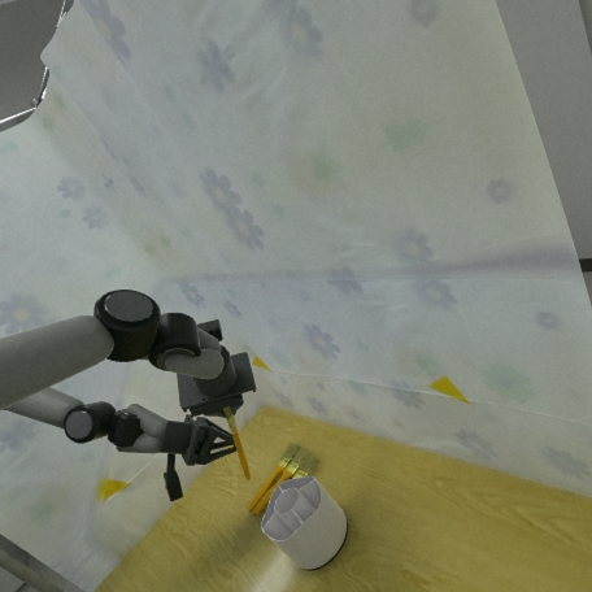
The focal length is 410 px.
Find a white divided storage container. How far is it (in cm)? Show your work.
Pixel: (309, 512)
Opposite edges: (274, 490), (338, 554)
Size in pixels = sqrt((338 - 274)^2 + (554 - 490)^2) = 91 px
Physical size ≈ 16.1 cm
Depth = focal length * physical size / size in pixels = 410 * 16.1 / 91 = 72.5 cm
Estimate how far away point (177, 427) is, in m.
0.741
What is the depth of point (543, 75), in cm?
176.1
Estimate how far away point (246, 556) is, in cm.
83.0
